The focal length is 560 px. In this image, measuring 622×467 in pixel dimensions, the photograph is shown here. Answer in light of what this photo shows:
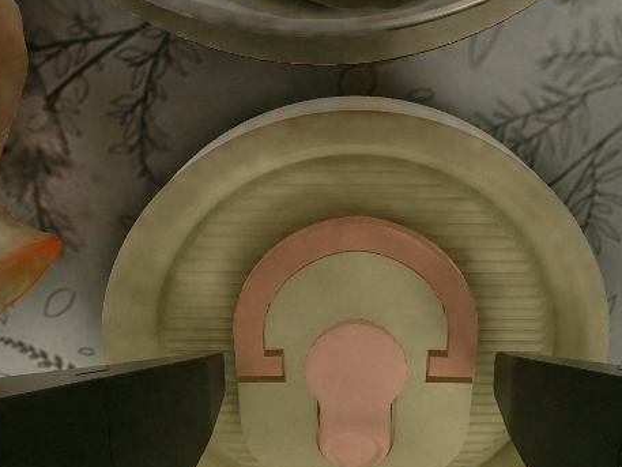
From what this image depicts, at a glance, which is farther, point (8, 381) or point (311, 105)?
point (311, 105)

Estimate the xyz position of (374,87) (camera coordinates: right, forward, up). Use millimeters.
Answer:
(15, 127, 33)

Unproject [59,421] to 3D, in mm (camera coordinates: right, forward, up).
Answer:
(-30, 71, -23)

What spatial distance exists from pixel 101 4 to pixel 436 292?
0.096m

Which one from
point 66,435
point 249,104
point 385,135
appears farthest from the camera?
point 249,104

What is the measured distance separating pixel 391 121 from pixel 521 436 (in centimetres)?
6.8

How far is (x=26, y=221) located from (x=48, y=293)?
2.0 centimetres

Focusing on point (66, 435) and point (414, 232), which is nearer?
point (66, 435)

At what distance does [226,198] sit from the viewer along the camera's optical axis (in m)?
0.126

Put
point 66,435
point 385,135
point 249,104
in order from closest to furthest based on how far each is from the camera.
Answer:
point 66,435
point 385,135
point 249,104

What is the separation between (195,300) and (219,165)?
1.44 inches

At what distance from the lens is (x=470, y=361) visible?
128 mm

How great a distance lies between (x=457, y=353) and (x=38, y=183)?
0.353 feet

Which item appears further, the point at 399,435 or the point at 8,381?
the point at 399,435

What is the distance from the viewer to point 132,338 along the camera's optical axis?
131 mm

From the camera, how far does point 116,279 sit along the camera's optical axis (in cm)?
12.5

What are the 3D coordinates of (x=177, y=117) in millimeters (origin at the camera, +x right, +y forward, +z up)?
(-31, 133, 27)

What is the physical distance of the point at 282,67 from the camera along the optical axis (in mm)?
127

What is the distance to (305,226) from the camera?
0.127 meters

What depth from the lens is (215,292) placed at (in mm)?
134

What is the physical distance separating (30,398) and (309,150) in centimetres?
6.8

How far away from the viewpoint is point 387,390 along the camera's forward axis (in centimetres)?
13.1

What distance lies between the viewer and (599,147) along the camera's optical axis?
0.128 m
